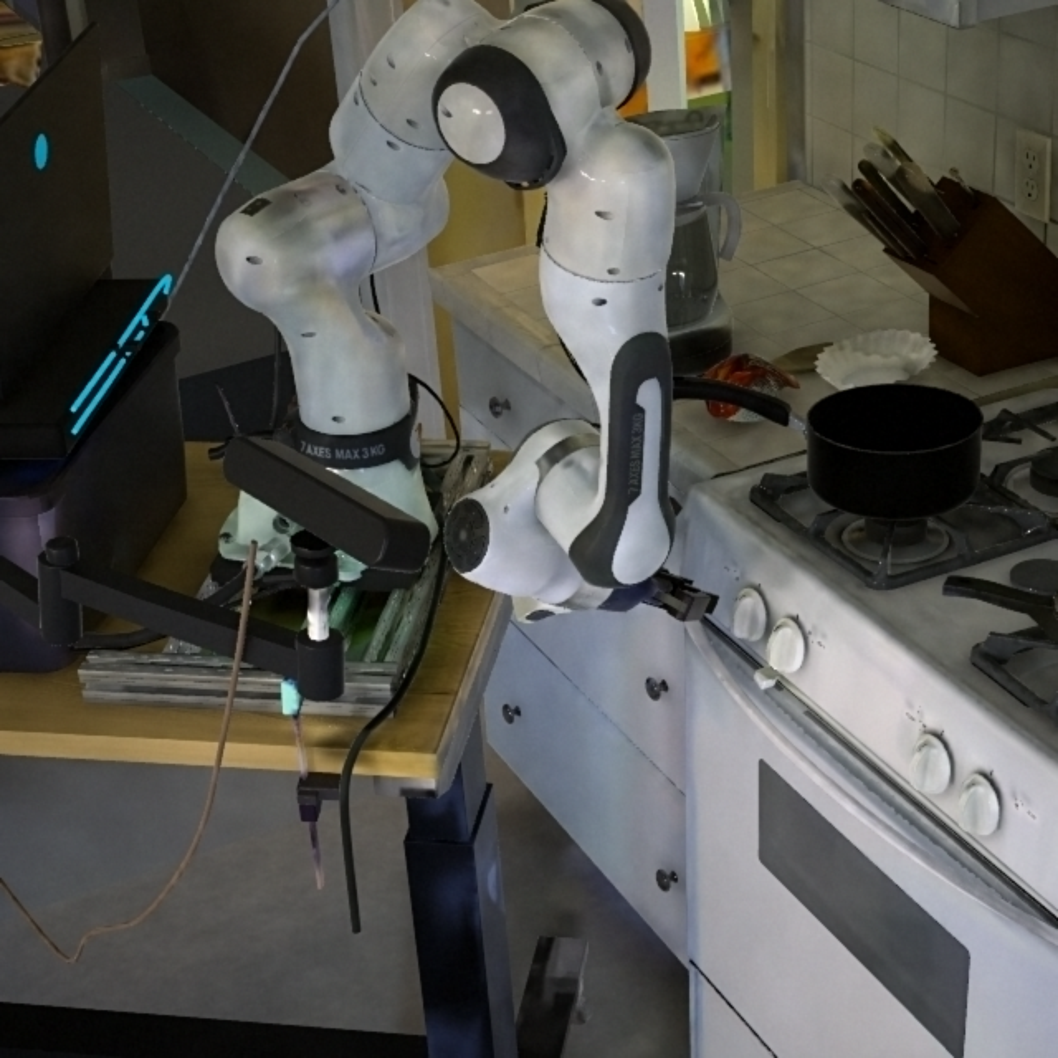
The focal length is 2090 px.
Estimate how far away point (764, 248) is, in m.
2.98
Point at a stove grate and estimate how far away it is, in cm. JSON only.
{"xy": [766, 493], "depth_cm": 232.9}
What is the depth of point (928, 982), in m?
2.10
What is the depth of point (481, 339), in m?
2.93
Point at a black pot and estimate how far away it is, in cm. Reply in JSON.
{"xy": [936, 473], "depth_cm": 217.4}
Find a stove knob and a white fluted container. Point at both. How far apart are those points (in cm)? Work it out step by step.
Stove knob: pixel (746, 617), depth ~ 223.6 cm
White fluted container: pixel (873, 351), depth ~ 259.8 cm
Difference in the image plane ~ 37.0 cm
Depth difference = 259.8 - 223.6 = 36.2 cm
Straight-line distance = sqrt(difference in the image plane**2 + depth difference**2) = sqrt(37.0**2 + 36.2**2) = 51.8 cm
